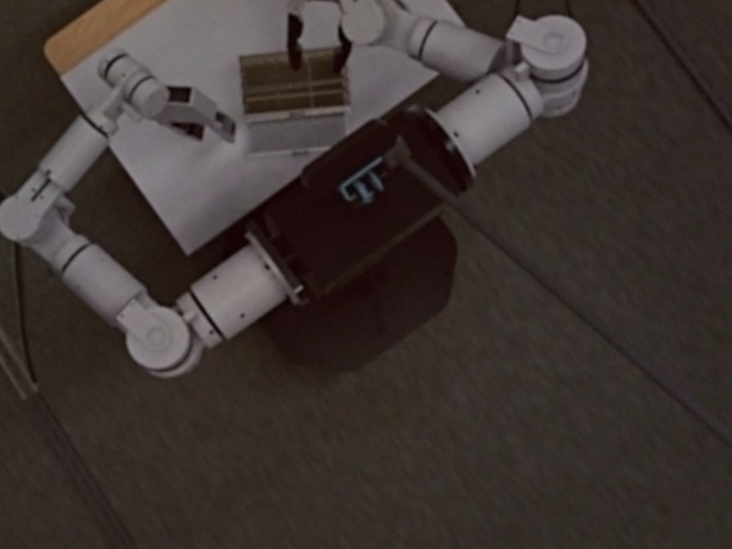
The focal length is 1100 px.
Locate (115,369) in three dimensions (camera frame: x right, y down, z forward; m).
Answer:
(-0.682, 0.258, 2.950)

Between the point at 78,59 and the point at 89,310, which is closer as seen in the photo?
the point at 78,59

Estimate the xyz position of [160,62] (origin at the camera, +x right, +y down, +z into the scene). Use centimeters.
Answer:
(-46.2, -47.8, 244.8)

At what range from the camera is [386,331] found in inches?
108.39

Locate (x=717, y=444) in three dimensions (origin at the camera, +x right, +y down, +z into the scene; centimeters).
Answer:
(91.0, 44.6, 304.6)

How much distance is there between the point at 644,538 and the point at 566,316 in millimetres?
609

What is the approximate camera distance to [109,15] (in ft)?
8.094

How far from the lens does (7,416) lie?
9.574 feet

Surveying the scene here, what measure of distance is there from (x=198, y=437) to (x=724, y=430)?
76.03 inches

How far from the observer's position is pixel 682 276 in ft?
10.097

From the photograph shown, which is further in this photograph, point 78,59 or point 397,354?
point 397,354

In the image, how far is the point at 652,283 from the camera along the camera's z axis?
307.0 centimetres

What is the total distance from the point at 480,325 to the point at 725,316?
2.103 ft

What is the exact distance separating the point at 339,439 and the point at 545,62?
4.595 feet

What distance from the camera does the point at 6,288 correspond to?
9.667ft

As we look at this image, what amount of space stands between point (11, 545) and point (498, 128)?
181.6 cm

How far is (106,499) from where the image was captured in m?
2.909

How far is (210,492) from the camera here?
2.941 meters

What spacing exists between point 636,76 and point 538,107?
1.277m

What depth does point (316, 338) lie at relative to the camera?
274.0 centimetres
